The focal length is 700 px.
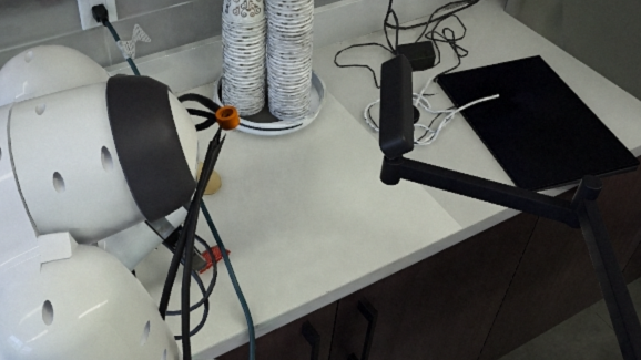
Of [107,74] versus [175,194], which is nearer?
[175,194]

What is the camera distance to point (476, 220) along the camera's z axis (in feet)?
4.273

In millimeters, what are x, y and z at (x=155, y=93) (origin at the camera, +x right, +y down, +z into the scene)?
(-109, -57, 454)

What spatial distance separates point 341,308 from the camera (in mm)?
1277

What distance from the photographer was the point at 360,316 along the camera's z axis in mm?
1343

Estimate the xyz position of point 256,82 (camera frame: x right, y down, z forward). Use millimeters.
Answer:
(-127, -195, 1383)

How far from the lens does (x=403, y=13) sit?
68.22 inches

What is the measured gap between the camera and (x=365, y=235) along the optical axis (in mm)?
1256

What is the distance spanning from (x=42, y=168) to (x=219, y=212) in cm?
84.0

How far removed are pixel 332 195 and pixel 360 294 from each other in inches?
7.29

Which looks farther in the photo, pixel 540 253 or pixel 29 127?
pixel 540 253

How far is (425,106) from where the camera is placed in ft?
4.967

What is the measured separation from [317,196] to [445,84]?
1.453 ft

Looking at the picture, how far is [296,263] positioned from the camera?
120.0cm

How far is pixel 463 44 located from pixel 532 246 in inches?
19.61

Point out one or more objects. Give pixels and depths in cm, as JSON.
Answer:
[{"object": "dark teal power cable", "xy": [243, 305], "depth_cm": 109.5}]

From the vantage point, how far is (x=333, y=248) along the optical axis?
1.229m
